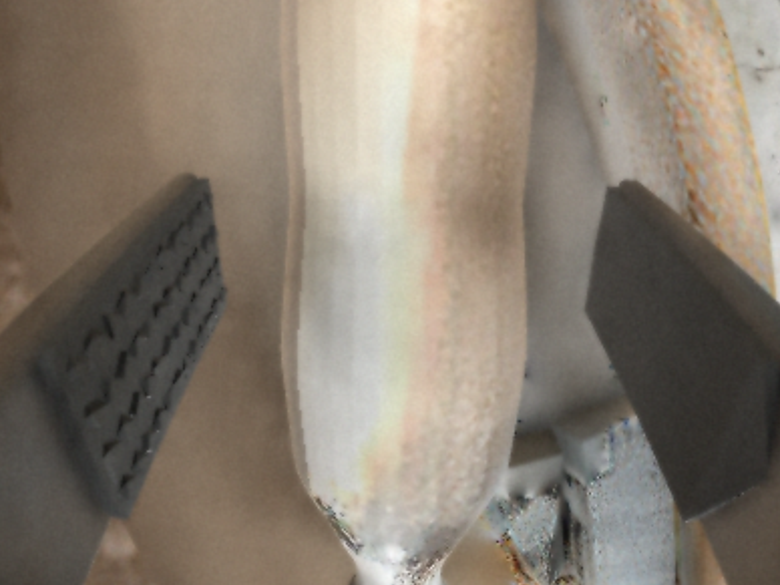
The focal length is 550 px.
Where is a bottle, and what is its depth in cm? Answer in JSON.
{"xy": [372, 368], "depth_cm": 10.1}
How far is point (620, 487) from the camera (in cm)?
14.1
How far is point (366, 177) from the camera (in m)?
0.097
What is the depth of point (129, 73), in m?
0.152
